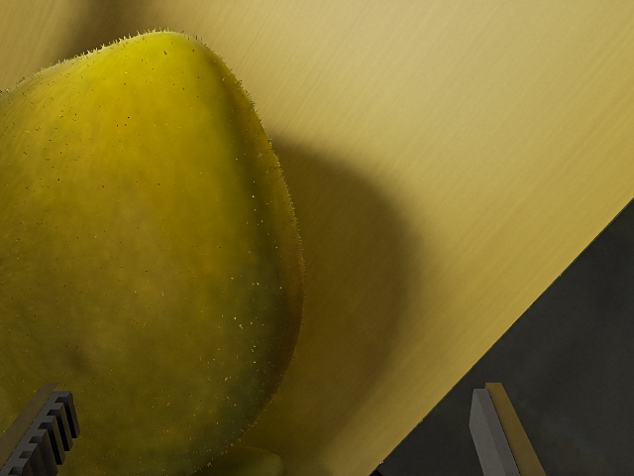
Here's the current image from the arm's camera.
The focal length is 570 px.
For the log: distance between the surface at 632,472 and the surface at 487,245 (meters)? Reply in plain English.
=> The direct distance between the surface at 632,472 and the surface at 487,245 works out to 0.846m.
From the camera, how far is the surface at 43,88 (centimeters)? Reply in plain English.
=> The surface at 43,88 is at a depth of 19.9cm.
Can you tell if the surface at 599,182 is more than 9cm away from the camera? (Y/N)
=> Y
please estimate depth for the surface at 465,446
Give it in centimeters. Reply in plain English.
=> Along the camera's viewing axis, the surface at 465,446 is 100.6cm out.
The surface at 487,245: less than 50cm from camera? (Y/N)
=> Y
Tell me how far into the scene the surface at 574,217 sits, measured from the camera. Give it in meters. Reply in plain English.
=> The distance between the lens and the surface at 574,217 is 0.215m.
